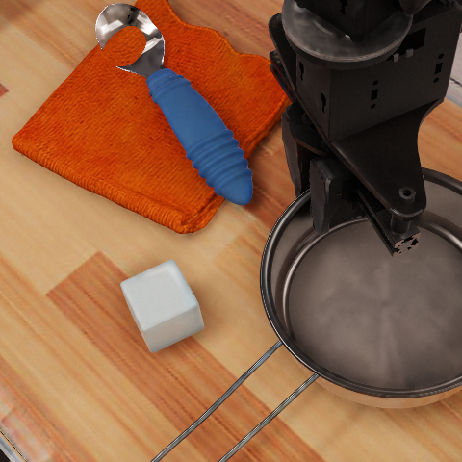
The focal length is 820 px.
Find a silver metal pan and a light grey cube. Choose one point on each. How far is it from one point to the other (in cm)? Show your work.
Silver metal pan: pixel (373, 308), depth ≈ 33.2 cm
Light grey cube: pixel (161, 292), depth ≈ 32.7 cm
Difference in the image plane ≈ 8.6 cm
Depth difference = 33.2 - 32.7 = 0.5 cm
Straight-line distance = √(difference in the image plane² + depth difference²) = √(8.6² + 0.5²) = 8.6 cm
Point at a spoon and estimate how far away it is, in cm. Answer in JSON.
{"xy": [191, 109], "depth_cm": 37.9}
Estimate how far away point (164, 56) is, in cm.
41.5
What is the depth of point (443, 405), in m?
0.316
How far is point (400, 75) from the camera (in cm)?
26.6
